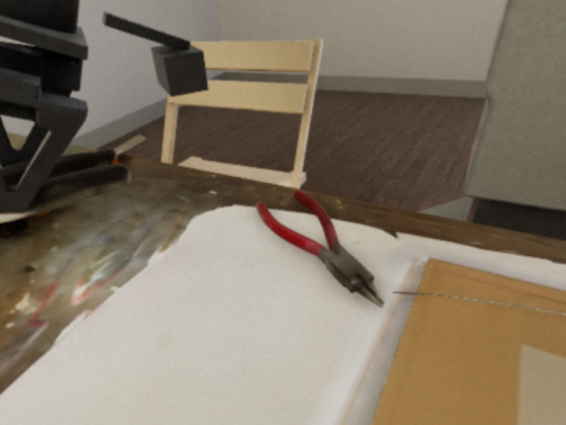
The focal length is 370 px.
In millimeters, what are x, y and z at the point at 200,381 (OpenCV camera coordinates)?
(-40, 82, 171)

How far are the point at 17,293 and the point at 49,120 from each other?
0.414 feet

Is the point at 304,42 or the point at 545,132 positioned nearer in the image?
the point at 545,132

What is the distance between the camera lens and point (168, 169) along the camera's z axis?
0.386 meters

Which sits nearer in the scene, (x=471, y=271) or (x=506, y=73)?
(x=471, y=271)

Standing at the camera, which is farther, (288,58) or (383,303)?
(288,58)

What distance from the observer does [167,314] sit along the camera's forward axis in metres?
0.205

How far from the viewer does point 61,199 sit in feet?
0.710

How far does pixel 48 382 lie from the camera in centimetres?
16.1

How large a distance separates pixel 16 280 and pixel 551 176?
21.03 inches

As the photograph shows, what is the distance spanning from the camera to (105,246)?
0.887ft

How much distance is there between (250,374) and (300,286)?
0.068m

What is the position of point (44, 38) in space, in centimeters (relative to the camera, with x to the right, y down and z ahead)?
(-10.6, -7.7, 16.2)

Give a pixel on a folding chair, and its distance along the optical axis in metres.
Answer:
[293, 93], 0.971 metres

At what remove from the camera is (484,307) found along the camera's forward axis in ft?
0.649

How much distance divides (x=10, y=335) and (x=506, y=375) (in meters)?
0.256

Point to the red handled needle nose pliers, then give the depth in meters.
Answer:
[361,276], 0.222 meters

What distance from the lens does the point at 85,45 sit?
0.568ft

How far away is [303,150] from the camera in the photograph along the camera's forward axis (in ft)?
3.234
